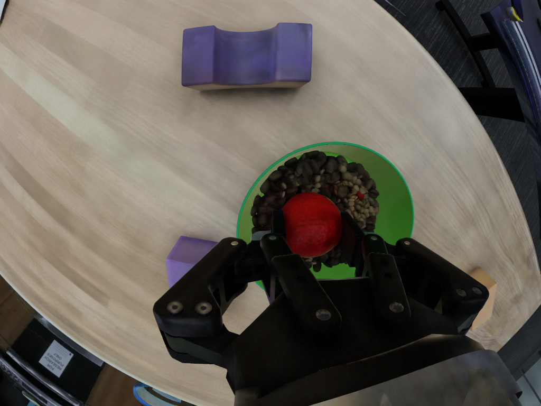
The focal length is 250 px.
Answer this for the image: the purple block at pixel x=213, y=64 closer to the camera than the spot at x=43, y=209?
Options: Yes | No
Yes
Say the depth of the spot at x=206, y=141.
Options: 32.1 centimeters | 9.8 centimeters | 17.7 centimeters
17.7 centimeters
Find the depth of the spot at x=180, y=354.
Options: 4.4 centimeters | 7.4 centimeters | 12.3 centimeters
7.4 centimeters
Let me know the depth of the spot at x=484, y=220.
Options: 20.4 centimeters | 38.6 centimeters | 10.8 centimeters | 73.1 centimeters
20.4 centimeters
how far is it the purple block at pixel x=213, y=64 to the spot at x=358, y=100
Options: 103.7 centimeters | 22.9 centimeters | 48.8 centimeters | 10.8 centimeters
10.8 centimeters
